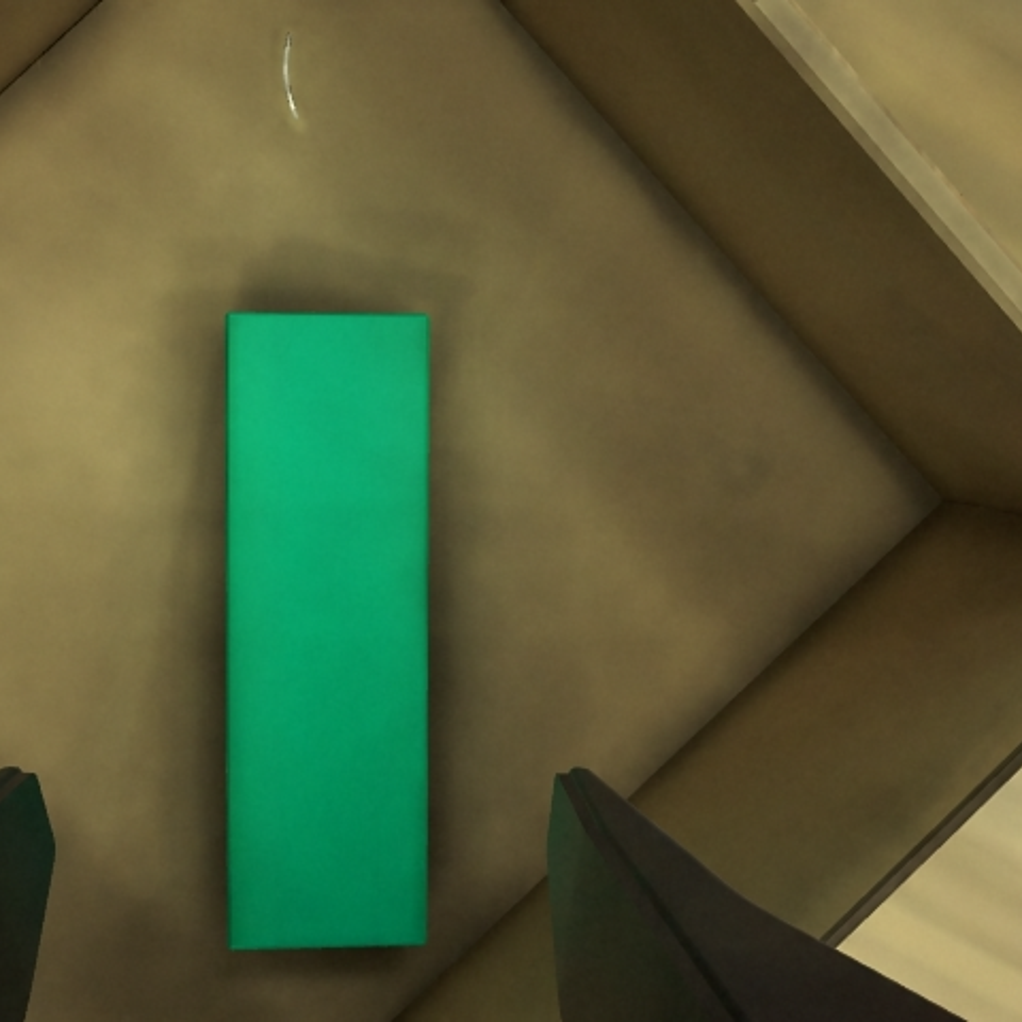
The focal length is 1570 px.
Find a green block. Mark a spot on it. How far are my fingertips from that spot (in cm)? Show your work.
Where the fingertips would meet: pixel (298, 805), depth ≈ 12.9 cm
Green block: pixel (294, 499), depth ≈ 21.8 cm
Forward = object depth - fingertip depth = 21.8 - 12.9 = 8.9 cm
Right of the fingertips ≈ -0.6 cm
Down from the fingertips ≈ -2.6 cm
Straight-line distance = sqrt(forward^2 + right^2 + down^2) = sqrt(8.9^2 + (-0.6)^2 + (-2.6)^2) = 9.3 cm
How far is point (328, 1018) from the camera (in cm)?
24.0
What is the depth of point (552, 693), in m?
0.238
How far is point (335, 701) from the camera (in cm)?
22.0
